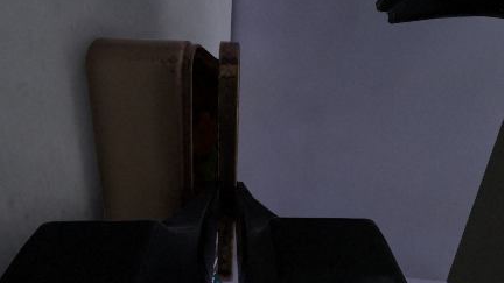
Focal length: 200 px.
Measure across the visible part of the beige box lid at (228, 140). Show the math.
True size ≈ 16.6 cm
Edge pixels: (227, 281), (229, 40)
Size in pixels = √((229 − 227)² + (281 − 40)²) = 241 px
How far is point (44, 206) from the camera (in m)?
0.098
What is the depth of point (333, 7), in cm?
63.9
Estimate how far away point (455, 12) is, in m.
0.187
